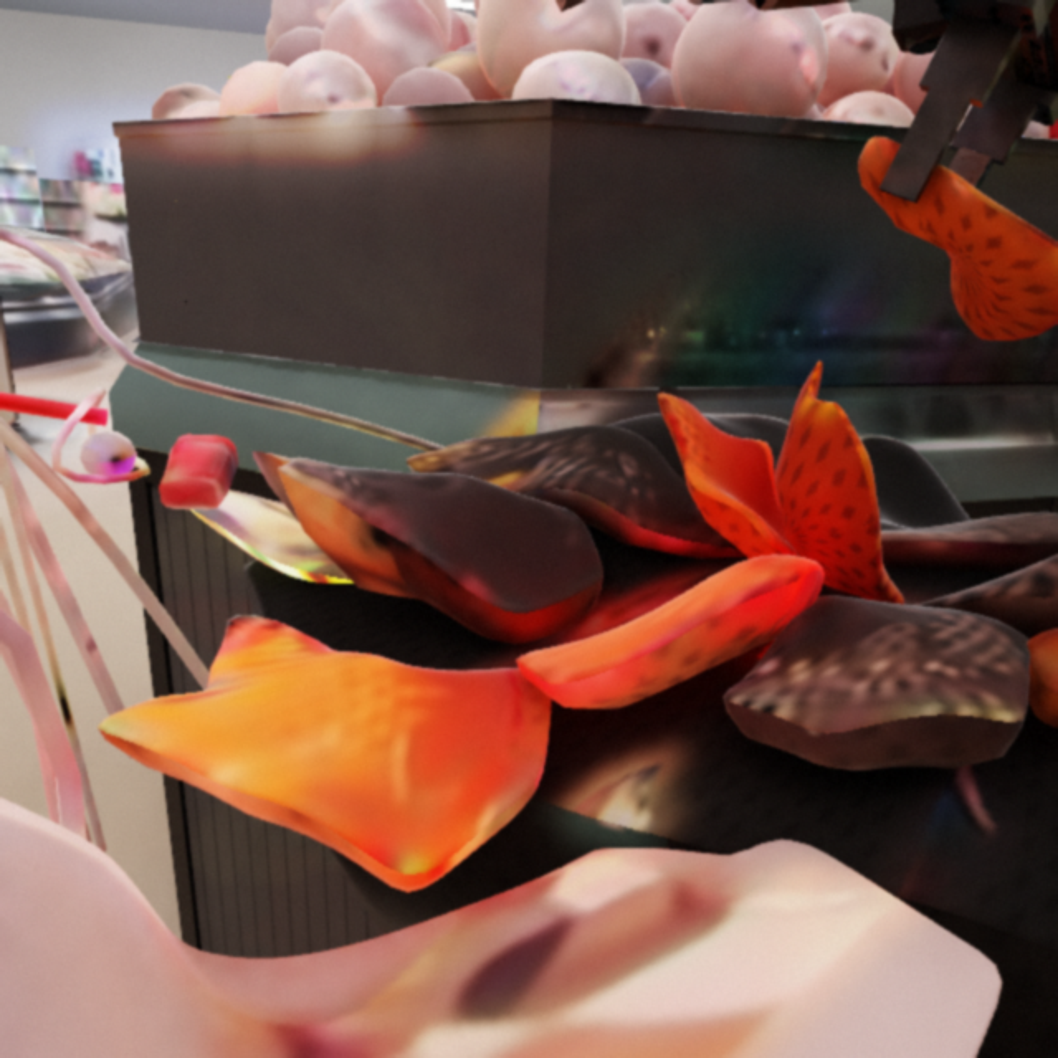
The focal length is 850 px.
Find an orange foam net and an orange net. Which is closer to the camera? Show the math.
Orange foam net: at (822, 460), depth ≈ 32.7 cm
Orange net: at (465, 749), depth ≈ 27.1 cm
Comparison: 27.1 < 32.7
Closer to the camera: orange net
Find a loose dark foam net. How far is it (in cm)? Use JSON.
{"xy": [878, 655], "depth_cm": 28.1}
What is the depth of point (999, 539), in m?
0.369
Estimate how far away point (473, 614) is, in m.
0.357
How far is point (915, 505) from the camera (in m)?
0.526
